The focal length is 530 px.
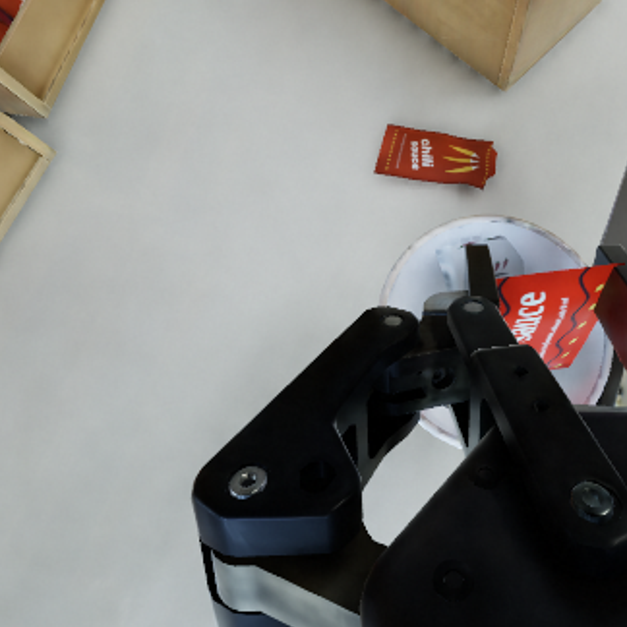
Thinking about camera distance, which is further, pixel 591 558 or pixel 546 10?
pixel 546 10

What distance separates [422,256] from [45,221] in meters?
0.261

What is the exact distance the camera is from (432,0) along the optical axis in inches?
12.11

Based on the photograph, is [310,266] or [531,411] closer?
[531,411]

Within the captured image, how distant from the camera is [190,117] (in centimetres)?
36.5

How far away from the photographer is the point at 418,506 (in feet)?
0.976

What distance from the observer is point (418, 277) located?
23.5 cm

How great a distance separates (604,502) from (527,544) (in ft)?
0.039

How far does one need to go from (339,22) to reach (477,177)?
0.161 meters

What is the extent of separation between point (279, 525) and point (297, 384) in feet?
0.089

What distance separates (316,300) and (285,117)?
0.129m

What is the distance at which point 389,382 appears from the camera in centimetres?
12.0

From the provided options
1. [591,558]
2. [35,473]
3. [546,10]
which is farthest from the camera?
[35,473]

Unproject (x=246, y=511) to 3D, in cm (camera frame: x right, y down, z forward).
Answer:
(-0.7, 2.5, 8.2)

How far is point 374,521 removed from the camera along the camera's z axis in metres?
0.301

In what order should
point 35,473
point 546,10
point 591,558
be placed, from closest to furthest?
point 591,558, point 546,10, point 35,473

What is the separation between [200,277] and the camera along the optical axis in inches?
13.50

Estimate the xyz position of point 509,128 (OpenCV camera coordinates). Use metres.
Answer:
(0.131, -0.123, 0.321)

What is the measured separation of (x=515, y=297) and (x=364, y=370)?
0.207ft

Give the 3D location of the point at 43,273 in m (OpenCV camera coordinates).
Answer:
(-0.156, -0.030, 0.362)

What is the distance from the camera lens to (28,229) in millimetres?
370

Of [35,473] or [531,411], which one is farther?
[35,473]

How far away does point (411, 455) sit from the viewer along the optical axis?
302 mm
